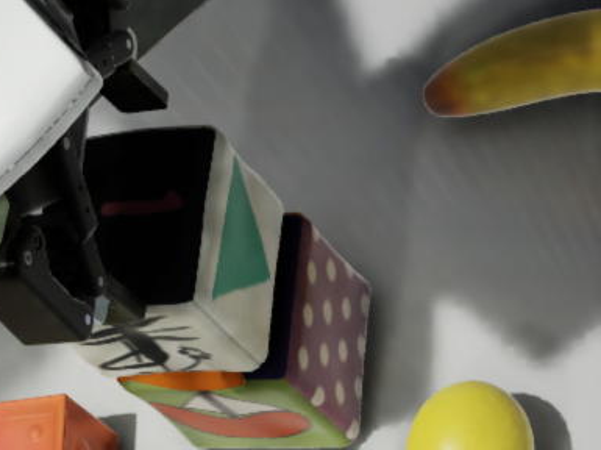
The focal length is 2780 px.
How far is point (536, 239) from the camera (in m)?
1.201
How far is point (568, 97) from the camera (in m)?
1.223
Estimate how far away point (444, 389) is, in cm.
113.9
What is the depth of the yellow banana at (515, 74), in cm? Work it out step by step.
Real size ≈ 3.3 cm
Endpoints: (507, 31), (521, 106)
Apparent size = √((521 - 507)² + (106 - 31)²) = 76 px
Distance from the camera = focal length · real size / apparent size = 2780 · 3.3 / 76 = 120.7 cm
